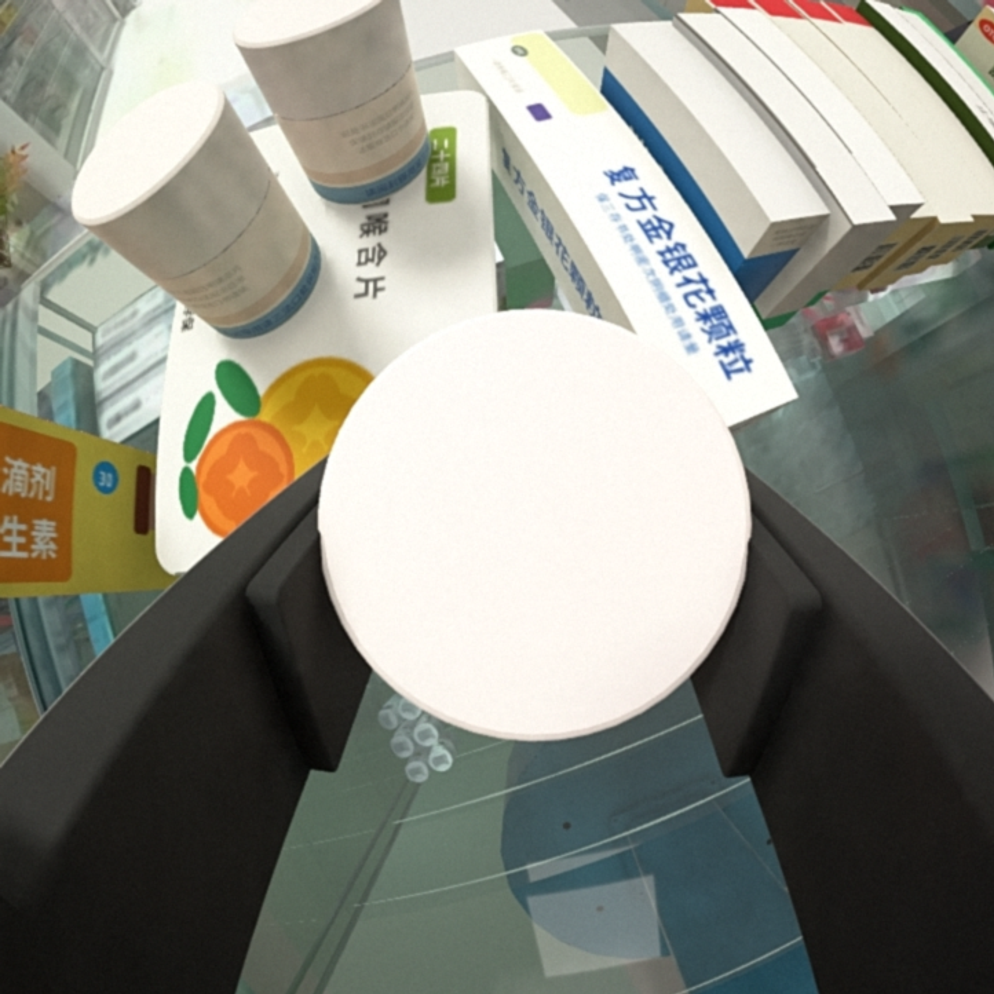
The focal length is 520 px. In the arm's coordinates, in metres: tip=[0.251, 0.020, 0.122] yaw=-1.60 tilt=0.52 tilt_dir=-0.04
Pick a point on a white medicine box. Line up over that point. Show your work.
White medicine box: at (833, 183)
Going straight down, the gripper lands at: (530, 524)
Offset right in the picture ~ 0.078 m
Offset up in the picture ~ 0.091 m
Picture right, in the arm's axes = (cos(yaw), sin(yaw)) = (cos(-1.60), sin(-1.60)) = (-0.029, -1.000)
Picture up, in the arm's axes = (-sin(yaw), cos(yaw)) = (1.000, -0.029)
Move = offset right * picture right + offset up * picture up = 0.078 * (-0.029, -1.000) + 0.091 * (1.000, -0.029) = (0.089, -0.081) m
New position = tip + move = (0.251, 0.020) + (0.089, -0.081) = (0.340, -0.061) m
Distance to move = sqrt(0.089**2 + (-0.081)**2) = 0.120 m
Lined up already (within 0.02 m)? 0.120 >= 0.02, so no
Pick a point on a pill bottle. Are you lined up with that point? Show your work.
Pill bottle: at (368, 141)
Going straight down, the gripper lands at: (530, 524)
Offset right in the picture ~ -0.044 m
Offset up in the picture ~ 0.100 m
Picture right, in the arm's axes = (cos(yaw), sin(yaw)) = (cos(-1.60), sin(-1.60)) = (-0.029, -1.000)
Picture up, in the arm's axes = (-sin(yaw), cos(yaw)) = (1.000, -0.029)
Move = offset right * picture right + offset up * picture up = -0.044 * (-0.029, -1.000) + 0.100 * (1.000, -0.029) = (0.101, 0.041) m
New position = tip + move = (0.251, 0.020) + (0.101, 0.041) = (0.352, 0.061) m
Distance to move = sqrt(0.101**2 + 0.041**2) = 0.109 m
Lined up (within 0.02 m)? 0.109 >= 0.02, so no
